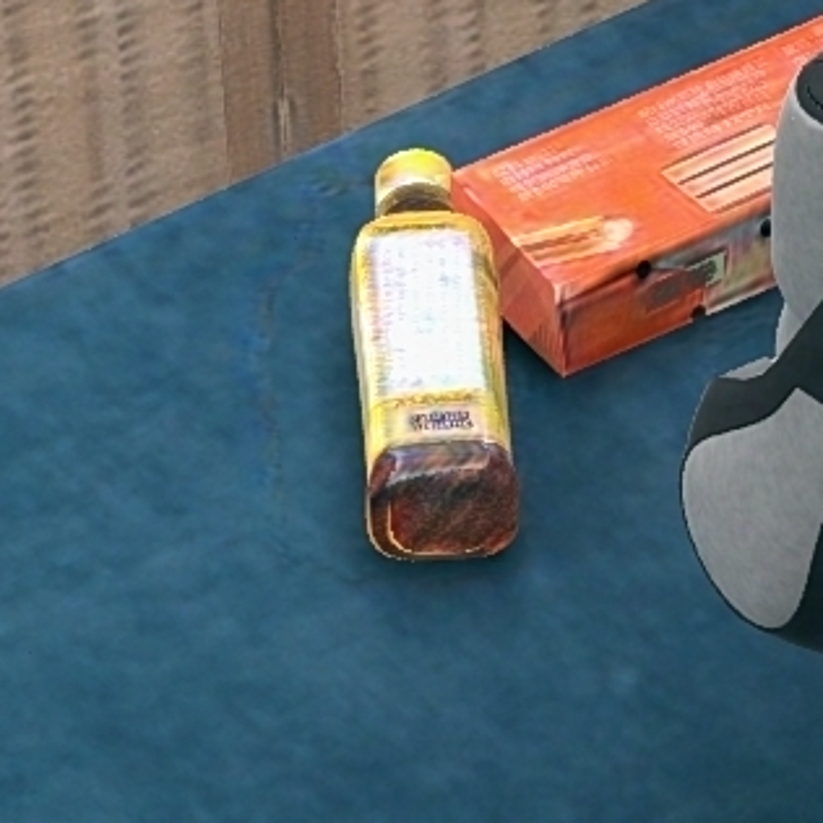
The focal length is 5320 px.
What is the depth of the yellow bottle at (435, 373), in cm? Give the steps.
Actual size ≈ 5.9 cm
Edge pixels: (359, 379), (504, 368)
Size in pixels = √((504 − 359)² + (379 − 368)²) = 145 px
Distance = focal length × actual size ÷ size in pixels = 5320 × 5.9 ÷ 145 = 216.5 cm
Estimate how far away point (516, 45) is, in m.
3.06
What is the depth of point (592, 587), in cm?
215.1
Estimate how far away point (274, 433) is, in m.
2.23
